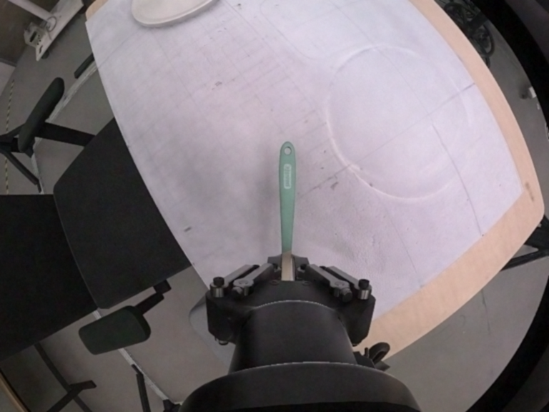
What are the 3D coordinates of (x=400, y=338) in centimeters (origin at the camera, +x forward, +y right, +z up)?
(29.7, 20.0, -21.1)

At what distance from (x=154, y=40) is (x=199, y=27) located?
8.1 cm

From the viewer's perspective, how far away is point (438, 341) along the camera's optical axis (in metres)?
0.879

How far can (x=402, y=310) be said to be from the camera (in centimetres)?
29.4

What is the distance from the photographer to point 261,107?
0.897 ft

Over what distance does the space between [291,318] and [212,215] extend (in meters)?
0.230

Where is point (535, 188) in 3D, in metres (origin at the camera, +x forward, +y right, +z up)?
(0.250, 0.499, 0.033)

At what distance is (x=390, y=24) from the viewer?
0.804 ft

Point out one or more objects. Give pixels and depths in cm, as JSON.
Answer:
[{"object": "green handled basting brush", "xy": [287, 178], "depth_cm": 22.0}]

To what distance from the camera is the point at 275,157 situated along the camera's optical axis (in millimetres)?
277

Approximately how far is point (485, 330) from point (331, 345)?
1592mm

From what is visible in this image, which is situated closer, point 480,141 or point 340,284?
point 340,284

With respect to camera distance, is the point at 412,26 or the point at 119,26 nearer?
the point at 412,26

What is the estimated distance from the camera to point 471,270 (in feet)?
0.912

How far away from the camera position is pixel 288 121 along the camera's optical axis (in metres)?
0.272

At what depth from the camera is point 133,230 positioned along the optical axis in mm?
528

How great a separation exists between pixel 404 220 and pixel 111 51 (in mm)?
546
